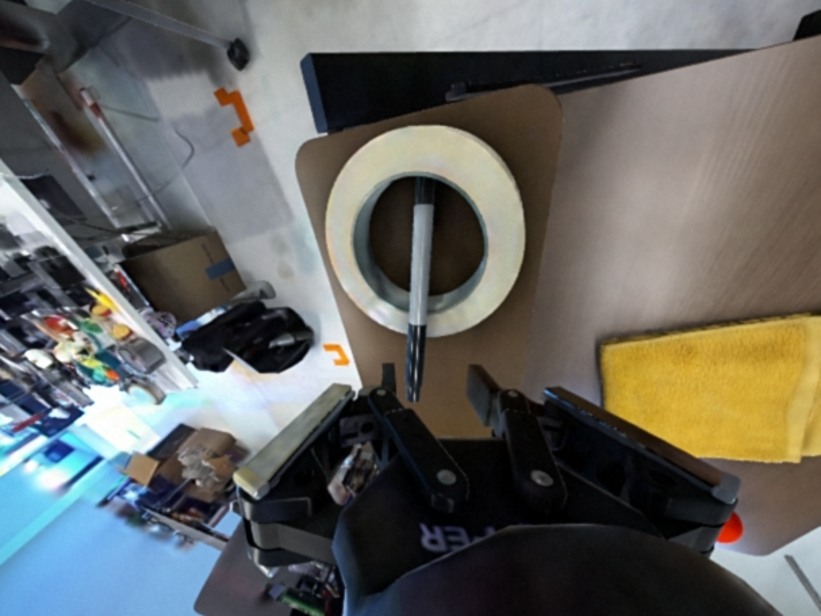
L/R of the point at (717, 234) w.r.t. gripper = right
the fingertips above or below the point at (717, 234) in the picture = below
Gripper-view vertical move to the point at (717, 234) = up
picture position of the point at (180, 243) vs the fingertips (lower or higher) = higher
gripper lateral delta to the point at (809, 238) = right: 30 cm
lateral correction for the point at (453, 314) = right
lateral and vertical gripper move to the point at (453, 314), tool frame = right: 1 cm and up: 4 cm
